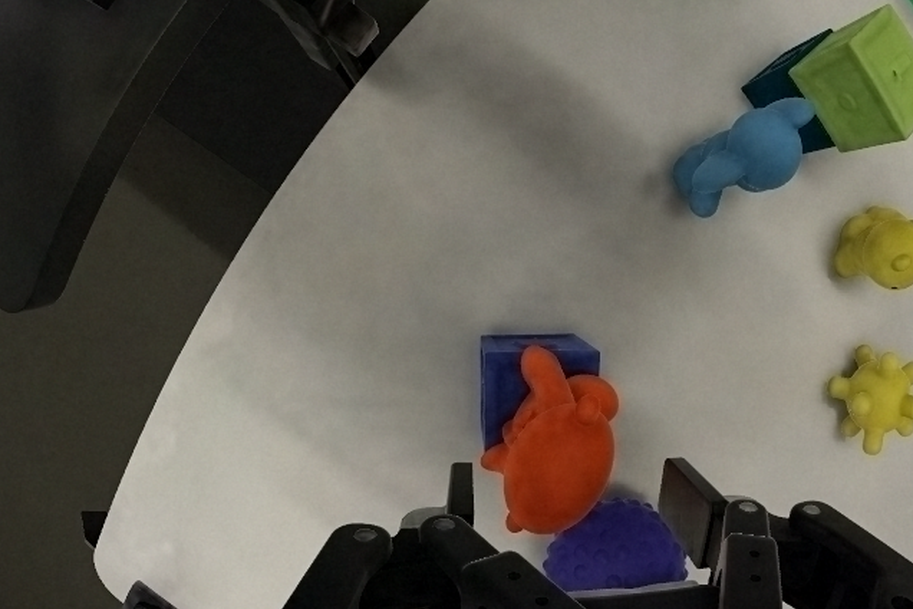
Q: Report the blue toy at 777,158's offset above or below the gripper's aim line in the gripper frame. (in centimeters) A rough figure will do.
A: Up by 12 cm
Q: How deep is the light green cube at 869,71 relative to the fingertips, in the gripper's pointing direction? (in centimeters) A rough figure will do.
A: 2 cm
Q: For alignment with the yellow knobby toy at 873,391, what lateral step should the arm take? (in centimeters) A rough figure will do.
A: Right by 23 cm
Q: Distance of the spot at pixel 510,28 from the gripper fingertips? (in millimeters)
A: 242 mm
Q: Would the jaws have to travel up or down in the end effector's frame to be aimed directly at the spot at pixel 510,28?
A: Up
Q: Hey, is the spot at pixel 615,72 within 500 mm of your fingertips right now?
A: Yep
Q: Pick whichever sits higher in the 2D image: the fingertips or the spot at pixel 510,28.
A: The spot at pixel 510,28
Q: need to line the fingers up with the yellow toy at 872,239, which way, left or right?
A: Right
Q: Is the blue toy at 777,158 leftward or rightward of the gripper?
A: Right
